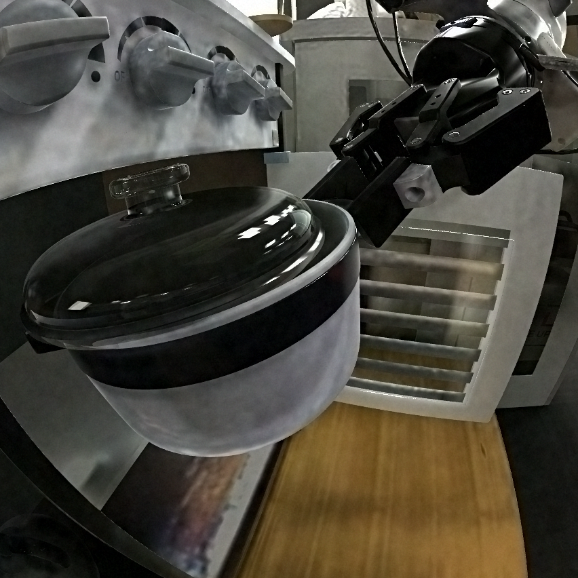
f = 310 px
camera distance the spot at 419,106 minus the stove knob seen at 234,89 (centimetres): -2.2
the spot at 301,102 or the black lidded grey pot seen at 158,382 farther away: spot at 301,102
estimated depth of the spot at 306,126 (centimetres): 59.4
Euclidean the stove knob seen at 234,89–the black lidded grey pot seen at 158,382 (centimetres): 17.3
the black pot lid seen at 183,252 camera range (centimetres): 6.6
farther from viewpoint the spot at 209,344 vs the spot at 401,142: spot at 401,142
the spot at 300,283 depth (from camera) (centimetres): 7.2
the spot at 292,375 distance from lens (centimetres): 8.1
